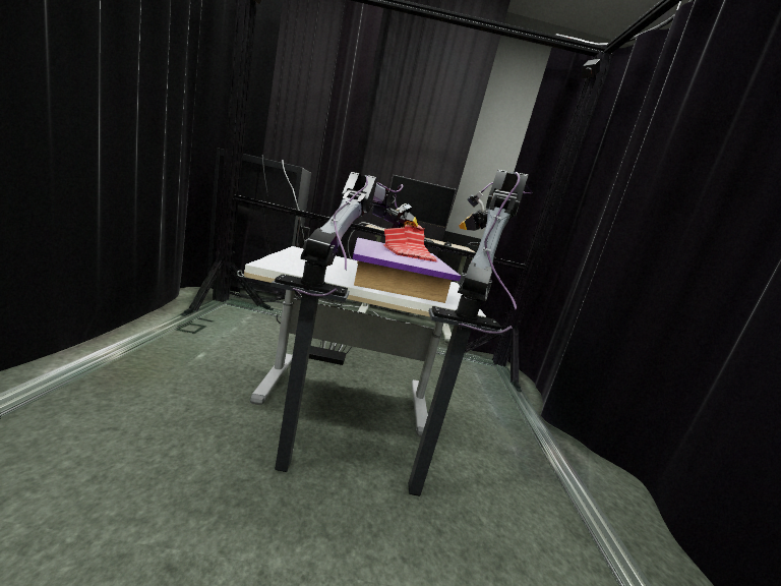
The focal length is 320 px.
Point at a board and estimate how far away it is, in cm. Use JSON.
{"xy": [407, 280], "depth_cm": 106.9}
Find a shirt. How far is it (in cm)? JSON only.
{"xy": [401, 247], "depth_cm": 126.7}
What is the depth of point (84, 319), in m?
1.470
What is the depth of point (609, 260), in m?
1.511
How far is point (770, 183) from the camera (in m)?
1.123
